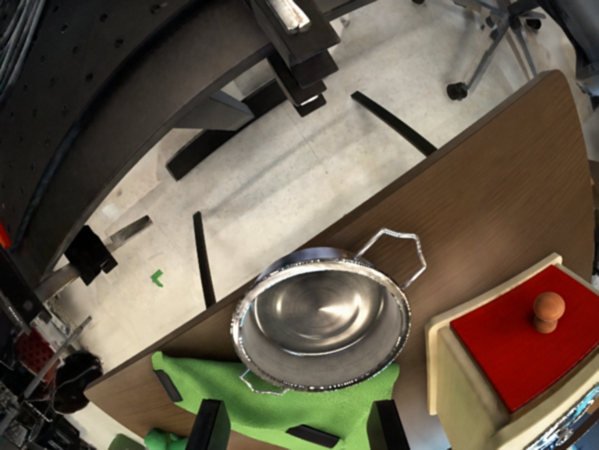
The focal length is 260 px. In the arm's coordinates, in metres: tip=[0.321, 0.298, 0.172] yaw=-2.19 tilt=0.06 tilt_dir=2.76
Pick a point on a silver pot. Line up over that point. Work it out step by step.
Silver pot: pixel (304, 344)
Spot straight below the gripper: (296, 300)
Error right in the picture: about 0.005 m
Error up in the picture: about -0.038 m
Picture right, in the arm's axes = (cos(yaw), sin(yaw)) = (cos(-2.19), sin(-2.19)) = (-0.580, -0.814)
Picture up, in the arm's axes = (-sin(yaw), cos(yaw)) = (0.814, -0.580)
Move = error right * picture right + error up * picture up = 0.005 * (-0.580, -0.814) + (-0.038) * (0.814, -0.580) = (-0.034, 0.018) m
Target = tip + move = (0.321, 0.298) + (-0.034, 0.018) = (0.287, 0.316) m
Length of the move = sqrt((-0.034)^2 + 0.018^2) = 0.038 m
Lined up before moving (within 0.02 m)? 0.038 >= 0.02, so no
